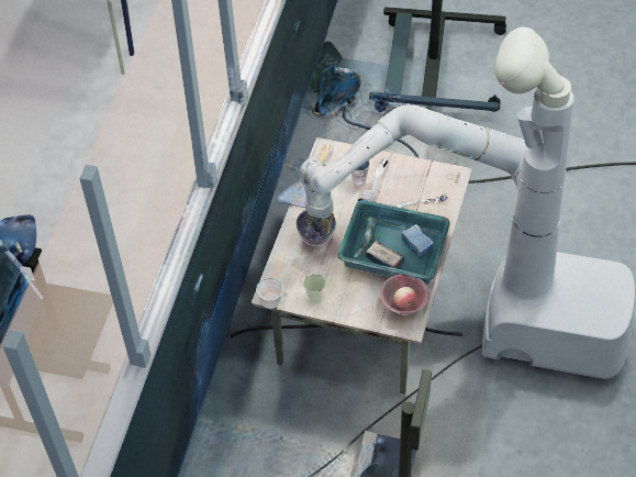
(1) Relative to the camera, is the green tray near (390, 232) nearer than the blue bag near (332, 85)?
Solution: yes
(2) Is the camera more than 10 feet away from the blue grey sponge near (423, 245)?
Solution: yes
(3) Tell me the distance from the viewpoint to the white cup near (266, 290).
Solution: ~14.2 feet
